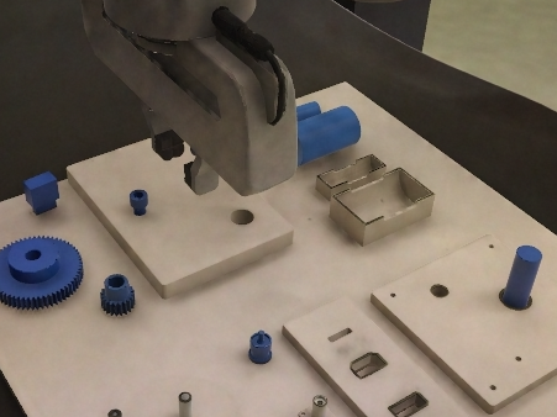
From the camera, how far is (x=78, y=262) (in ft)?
1.936

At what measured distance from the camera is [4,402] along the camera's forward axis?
520mm

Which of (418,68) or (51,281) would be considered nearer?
(51,281)

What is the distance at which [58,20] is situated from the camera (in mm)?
882

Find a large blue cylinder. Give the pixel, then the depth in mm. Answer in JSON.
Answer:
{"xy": [341, 127], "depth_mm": 697}

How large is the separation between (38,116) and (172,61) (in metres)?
0.276

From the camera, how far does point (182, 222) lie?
2.037ft

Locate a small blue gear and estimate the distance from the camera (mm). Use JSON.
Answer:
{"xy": [116, 285], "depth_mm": 572}

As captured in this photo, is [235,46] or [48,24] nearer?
[235,46]

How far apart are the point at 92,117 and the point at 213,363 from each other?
11.70 inches

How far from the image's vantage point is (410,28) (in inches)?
42.33

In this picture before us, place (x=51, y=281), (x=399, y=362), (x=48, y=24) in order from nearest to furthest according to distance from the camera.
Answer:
(x=399, y=362) < (x=51, y=281) < (x=48, y=24)

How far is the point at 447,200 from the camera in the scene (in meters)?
0.676

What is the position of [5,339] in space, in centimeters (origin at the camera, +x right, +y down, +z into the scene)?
(-17.0, 8.2, 54.8)

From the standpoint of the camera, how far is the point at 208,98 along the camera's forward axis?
0.493 metres

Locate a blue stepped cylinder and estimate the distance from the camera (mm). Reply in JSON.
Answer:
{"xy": [261, 348], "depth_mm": 534}

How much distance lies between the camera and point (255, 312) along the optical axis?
57.6cm

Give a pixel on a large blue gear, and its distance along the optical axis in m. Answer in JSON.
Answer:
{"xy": [19, 274], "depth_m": 0.568}

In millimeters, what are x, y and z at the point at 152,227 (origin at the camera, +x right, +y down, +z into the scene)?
(-88, 13, 615)

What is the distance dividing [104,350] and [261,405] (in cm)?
10.5

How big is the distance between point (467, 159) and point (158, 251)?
27.9 cm
